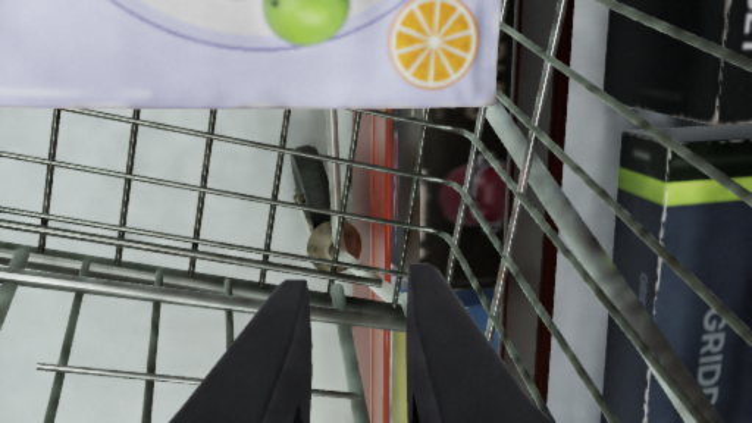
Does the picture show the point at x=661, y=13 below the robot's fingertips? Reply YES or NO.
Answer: NO
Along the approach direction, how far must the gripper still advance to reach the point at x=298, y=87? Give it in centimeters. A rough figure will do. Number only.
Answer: 6
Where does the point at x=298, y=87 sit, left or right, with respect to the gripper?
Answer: left
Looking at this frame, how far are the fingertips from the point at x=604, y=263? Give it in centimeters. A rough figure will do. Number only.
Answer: 17
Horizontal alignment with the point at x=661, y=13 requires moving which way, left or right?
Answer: right
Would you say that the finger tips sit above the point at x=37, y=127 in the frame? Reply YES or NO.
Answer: NO
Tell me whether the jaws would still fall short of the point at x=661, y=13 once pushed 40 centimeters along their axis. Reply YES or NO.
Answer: NO
